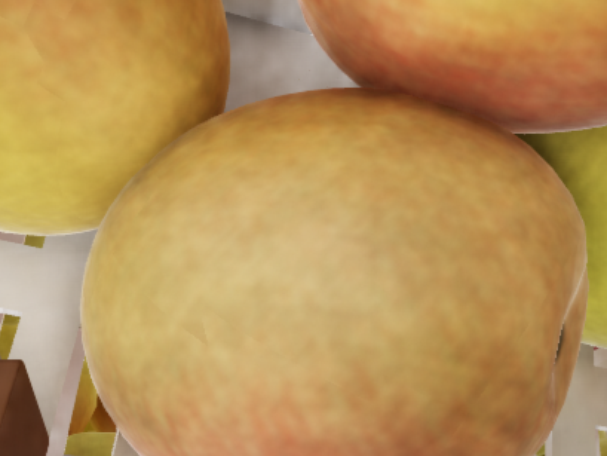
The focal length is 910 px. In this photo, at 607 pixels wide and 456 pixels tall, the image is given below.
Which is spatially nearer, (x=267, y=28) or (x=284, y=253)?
(x=284, y=253)

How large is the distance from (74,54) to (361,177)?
33 mm

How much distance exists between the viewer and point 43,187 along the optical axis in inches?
4.13

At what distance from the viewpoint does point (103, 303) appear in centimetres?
9.8

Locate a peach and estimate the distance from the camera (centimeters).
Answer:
(355, 269), 8.6 centimeters

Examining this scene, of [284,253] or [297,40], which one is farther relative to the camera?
[297,40]

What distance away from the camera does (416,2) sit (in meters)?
0.090

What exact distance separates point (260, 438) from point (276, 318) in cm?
1.3

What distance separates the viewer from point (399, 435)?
88 millimetres

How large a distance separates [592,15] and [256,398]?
48 mm

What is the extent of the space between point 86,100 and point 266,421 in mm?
39

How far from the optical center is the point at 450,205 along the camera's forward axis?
0.089 metres

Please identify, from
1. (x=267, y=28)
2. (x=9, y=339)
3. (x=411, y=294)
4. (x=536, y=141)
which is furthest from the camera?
(x=9, y=339)

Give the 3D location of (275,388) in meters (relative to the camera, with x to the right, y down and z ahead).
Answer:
(-0.003, 0.015, 0.087)

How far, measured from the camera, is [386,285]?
86 mm

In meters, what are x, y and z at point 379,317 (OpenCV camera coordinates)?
(0.007, 0.008, 0.085)

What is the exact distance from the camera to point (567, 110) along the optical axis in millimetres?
97

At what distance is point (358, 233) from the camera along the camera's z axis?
87 mm
